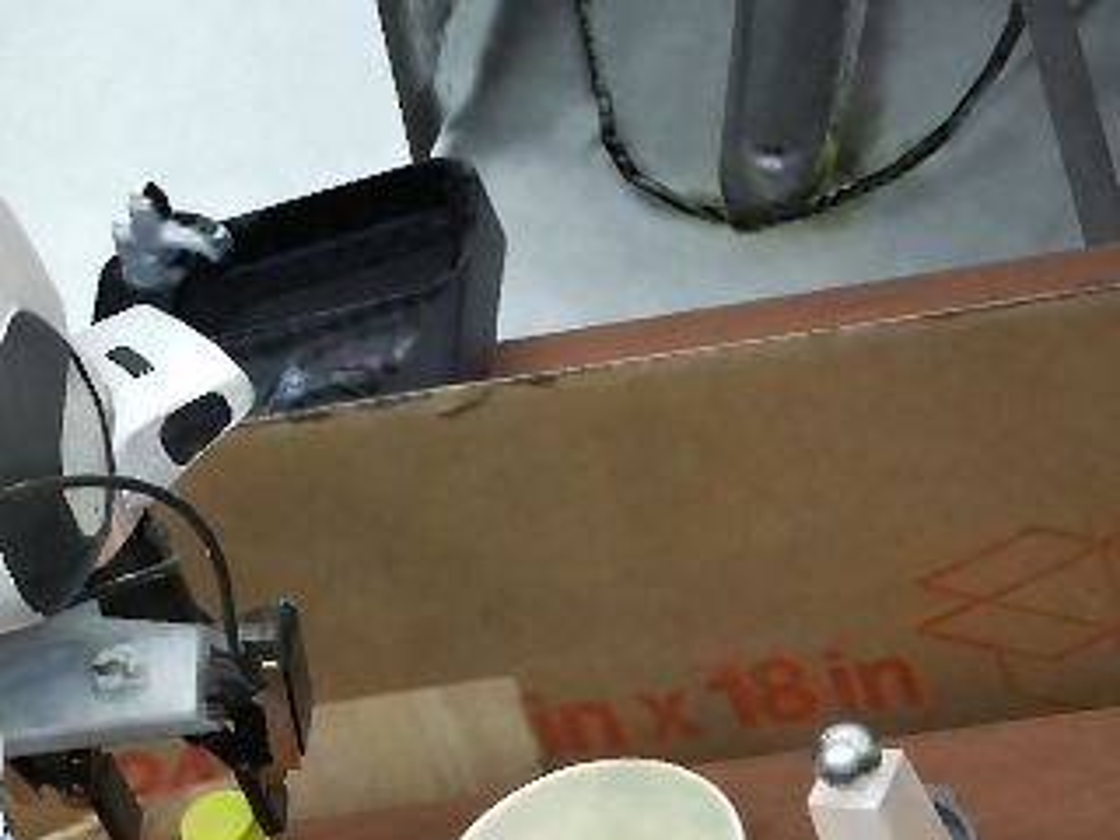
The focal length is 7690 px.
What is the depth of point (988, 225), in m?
4.26
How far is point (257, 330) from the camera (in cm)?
338.1
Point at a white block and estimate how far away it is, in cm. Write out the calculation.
Pixel: (880, 827)
Opposite edges: (819, 836), (930, 801)
Apparent span = √((930 - 819)² + (836 - 801)²) = 116 px
Physical span ≈ 4.4 cm
Depth = focal length · physical span / apparent span = 7690 · 4.4 / 116 = 291.7 cm
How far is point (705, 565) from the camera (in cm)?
298.0
